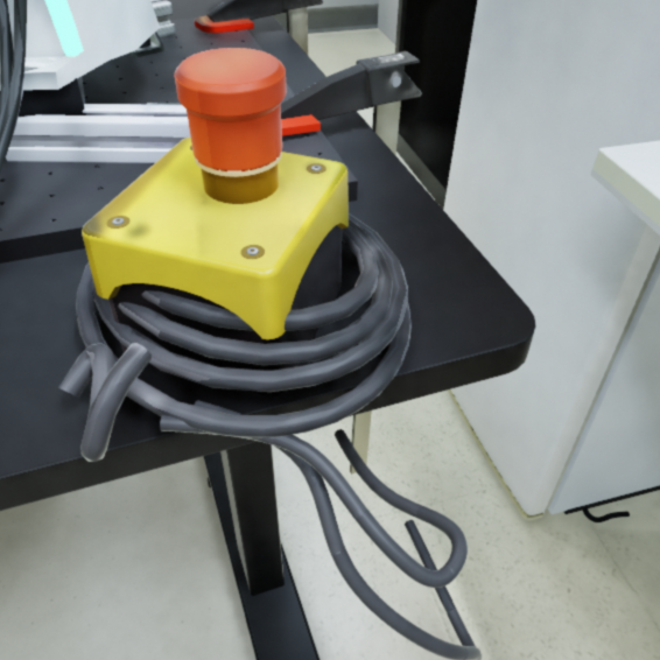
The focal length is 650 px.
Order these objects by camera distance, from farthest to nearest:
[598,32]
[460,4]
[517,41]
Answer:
[460,4] > [517,41] > [598,32]

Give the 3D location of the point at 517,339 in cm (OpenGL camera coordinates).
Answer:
(8.3, -0.4, -28.7)

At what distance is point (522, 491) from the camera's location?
3.540ft

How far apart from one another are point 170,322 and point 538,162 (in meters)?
0.74

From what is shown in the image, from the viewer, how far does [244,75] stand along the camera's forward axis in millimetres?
221

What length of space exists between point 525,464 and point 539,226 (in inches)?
15.67

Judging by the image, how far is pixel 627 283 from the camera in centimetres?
75.6

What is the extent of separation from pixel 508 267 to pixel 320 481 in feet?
2.65

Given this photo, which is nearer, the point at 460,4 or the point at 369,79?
the point at 369,79

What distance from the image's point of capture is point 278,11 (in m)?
0.56

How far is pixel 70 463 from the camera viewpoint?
24.1cm

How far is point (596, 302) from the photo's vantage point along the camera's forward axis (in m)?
0.80

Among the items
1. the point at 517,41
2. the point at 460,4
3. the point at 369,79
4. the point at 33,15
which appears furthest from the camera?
the point at 460,4

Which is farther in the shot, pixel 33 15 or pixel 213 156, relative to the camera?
pixel 33 15

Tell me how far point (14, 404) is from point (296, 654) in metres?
0.74

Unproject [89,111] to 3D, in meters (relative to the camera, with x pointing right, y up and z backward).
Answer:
(-0.138, 0.125, -0.372)

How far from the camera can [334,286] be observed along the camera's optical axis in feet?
0.99

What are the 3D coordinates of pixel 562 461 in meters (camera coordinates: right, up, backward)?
(0.356, -0.200, -0.990)

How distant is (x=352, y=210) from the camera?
36.5 centimetres

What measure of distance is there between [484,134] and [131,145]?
73.9 centimetres

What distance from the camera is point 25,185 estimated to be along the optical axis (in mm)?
358

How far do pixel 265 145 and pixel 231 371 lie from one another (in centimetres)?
8.4

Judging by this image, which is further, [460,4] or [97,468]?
[460,4]
